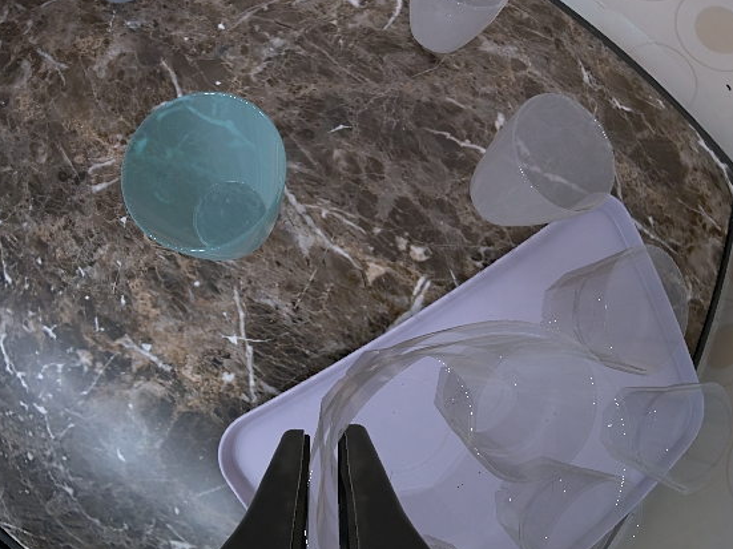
The straight-line distance between the teal green glass seen at (214, 142) and the frosted clear glass seen at (546, 146) is twenty-three centimetres.
The straight-line distance between the spot at (605, 19) and the spot at (119, 503) is sixty-six centimetres.
The straight-line distance between the spot at (249, 84) and the spot at (433, 214) is seventeen centimetres.
The straight-line distance between the spot at (72, 364) and the spot at (21, 307) is six centimetres.
The camera sees the frosted clear glass seen at (546, 146) at a depth of thirty centimetres.
By my estimate, the teal green glass seen at (214, 142) is twenty-four centimetres from the camera.
